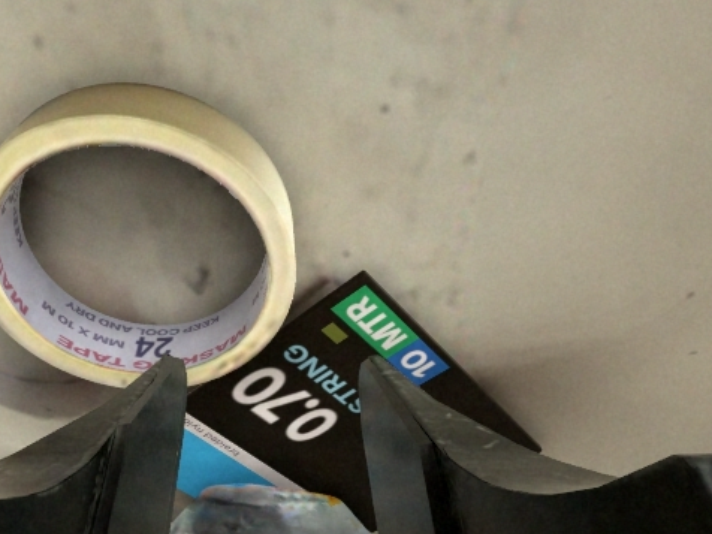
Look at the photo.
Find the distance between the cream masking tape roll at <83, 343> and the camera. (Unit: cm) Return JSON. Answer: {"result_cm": 17.8}
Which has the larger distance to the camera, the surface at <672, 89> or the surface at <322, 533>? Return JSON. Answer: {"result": "surface at <322, 533>"}
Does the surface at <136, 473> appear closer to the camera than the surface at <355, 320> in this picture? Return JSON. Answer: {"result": true}
